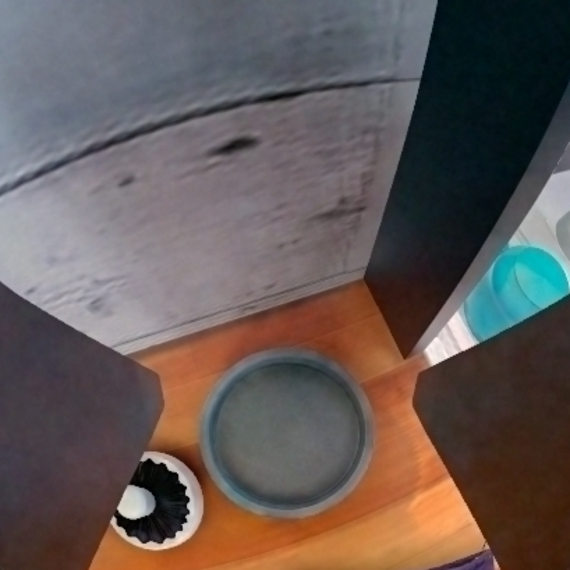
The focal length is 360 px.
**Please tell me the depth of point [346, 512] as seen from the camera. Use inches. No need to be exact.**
5

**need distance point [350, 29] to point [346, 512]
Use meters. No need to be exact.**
0.17

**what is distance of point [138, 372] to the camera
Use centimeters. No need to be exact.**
8

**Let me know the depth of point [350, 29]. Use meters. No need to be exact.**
0.07

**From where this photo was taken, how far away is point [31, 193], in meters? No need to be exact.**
0.07

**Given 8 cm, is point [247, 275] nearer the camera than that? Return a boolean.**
False

